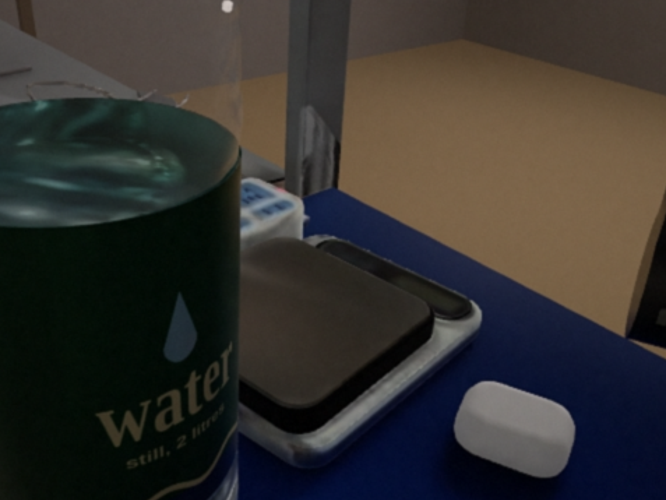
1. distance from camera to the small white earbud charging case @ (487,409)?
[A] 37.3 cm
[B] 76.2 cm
A
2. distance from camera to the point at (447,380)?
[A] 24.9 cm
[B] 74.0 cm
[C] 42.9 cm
C
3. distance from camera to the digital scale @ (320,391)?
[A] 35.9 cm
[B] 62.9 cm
A
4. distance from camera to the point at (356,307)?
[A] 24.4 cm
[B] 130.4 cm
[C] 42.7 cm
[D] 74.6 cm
C
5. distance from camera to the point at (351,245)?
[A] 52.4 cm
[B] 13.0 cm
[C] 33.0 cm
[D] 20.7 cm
A
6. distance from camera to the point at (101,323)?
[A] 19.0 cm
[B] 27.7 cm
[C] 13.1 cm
A
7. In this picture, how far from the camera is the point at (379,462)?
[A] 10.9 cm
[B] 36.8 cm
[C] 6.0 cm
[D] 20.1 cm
B
